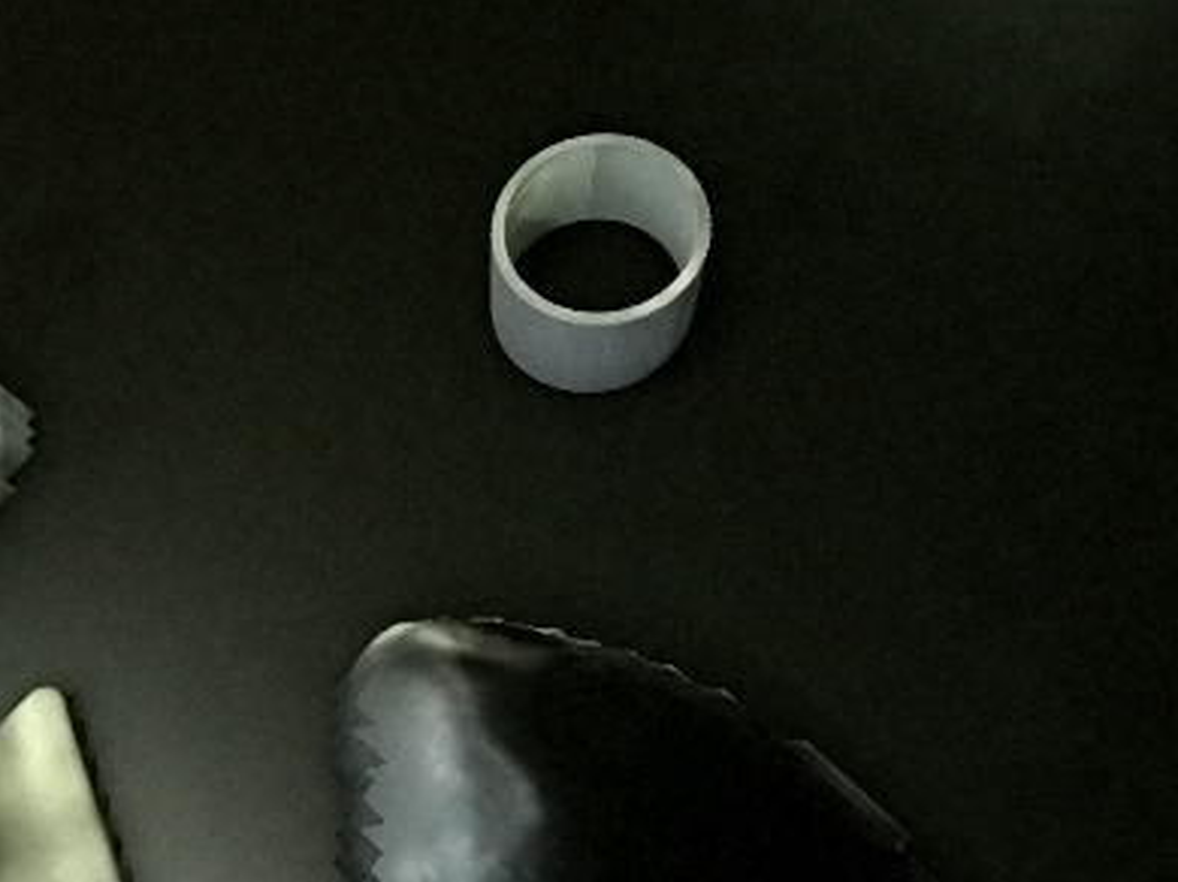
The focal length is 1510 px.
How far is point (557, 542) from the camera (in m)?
0.572
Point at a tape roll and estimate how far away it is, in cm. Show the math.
Pixel: (554, 348)
Opposite edges: (601, 133), (601, 392)
Apparent size = 392 - 133 = 259 px
Real size ≈ 10.3 cm
Distance from the camera = focal length * real size / apparent size = 1510 * 10.3 / 259 = 60.1 cm
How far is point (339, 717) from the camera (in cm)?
53.6
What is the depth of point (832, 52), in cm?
68.3
